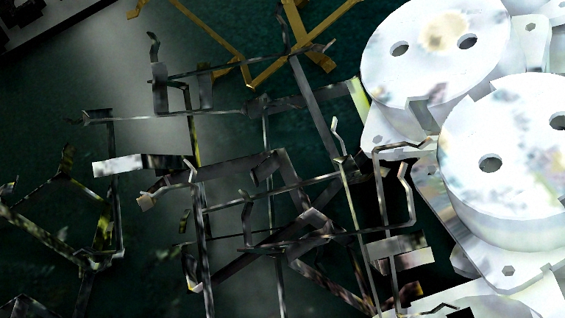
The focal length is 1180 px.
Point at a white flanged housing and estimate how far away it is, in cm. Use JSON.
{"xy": [517, 210], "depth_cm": 26.1}
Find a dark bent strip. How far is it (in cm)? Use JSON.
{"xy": [6, 218], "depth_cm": 33.5}
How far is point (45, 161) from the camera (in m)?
0.400
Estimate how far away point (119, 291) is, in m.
0.344
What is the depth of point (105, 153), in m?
0.391
